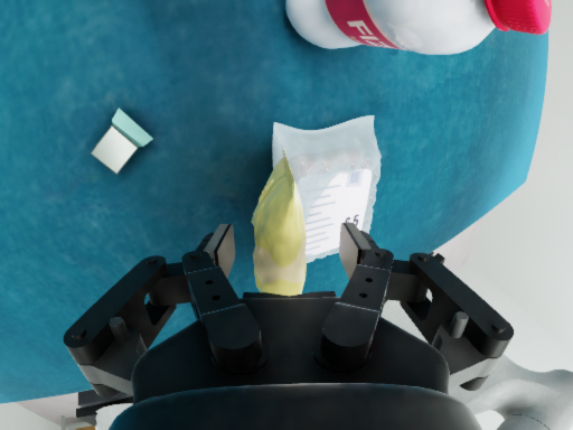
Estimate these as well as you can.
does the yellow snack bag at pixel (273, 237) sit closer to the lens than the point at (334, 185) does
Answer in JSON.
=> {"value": true}
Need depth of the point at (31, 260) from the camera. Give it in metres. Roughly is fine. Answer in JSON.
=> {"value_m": 0.15}
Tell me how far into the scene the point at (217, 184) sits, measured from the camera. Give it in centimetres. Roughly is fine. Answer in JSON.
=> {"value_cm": 19}
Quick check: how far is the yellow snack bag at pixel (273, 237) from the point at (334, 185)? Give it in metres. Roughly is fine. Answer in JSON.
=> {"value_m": 0.08}
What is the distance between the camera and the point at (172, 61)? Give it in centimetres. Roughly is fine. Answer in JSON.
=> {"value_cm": 14}
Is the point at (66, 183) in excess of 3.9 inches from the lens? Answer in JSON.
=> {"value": true}
